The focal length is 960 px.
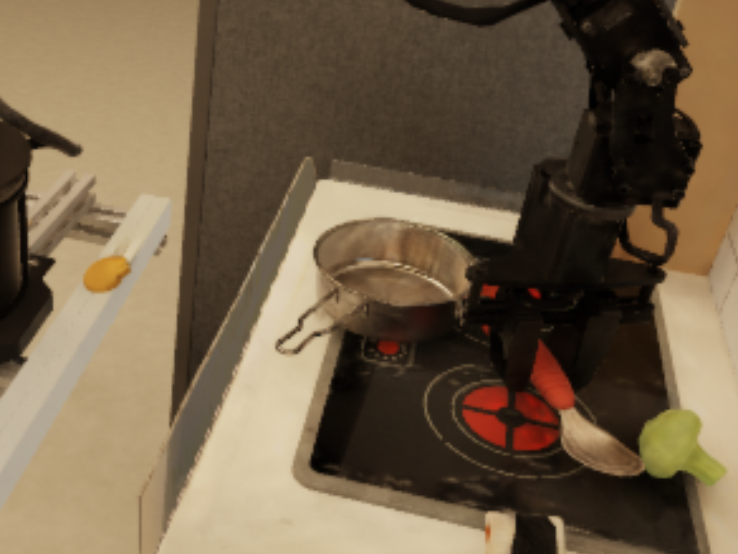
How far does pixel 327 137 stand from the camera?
87.5cm

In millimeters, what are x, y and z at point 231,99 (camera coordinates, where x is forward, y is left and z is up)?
(870, 126, 161)

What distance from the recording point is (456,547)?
0.438 metres

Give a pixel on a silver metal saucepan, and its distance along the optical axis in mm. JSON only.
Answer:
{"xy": [390, 282], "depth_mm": 612}

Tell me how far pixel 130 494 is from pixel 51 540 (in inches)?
5.31

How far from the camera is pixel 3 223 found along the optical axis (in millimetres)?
425

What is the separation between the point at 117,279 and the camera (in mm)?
503

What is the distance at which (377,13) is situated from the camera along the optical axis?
2.697ft

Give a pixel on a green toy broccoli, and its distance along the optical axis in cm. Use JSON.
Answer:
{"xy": [665, 454], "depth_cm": 48.1}

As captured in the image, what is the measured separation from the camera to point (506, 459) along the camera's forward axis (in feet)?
1.604

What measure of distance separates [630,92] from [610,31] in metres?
0.027

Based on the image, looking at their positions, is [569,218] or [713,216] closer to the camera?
[569,218]

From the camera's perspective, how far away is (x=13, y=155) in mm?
427

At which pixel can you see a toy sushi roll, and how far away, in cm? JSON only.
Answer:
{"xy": [542, 545], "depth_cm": 40.0}

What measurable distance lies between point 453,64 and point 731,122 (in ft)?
0.865

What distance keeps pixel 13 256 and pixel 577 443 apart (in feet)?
0.932

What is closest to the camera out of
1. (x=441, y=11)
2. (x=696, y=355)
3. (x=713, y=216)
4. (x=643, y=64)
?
(x=643, y=64)

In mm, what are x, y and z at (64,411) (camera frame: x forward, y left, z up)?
(1459, 481, -211)

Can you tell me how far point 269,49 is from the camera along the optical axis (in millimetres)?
845

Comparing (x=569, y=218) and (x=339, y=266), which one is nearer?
(x=569, y=218)

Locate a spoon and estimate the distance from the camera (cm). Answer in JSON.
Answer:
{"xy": [610, 454], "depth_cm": 47.0}
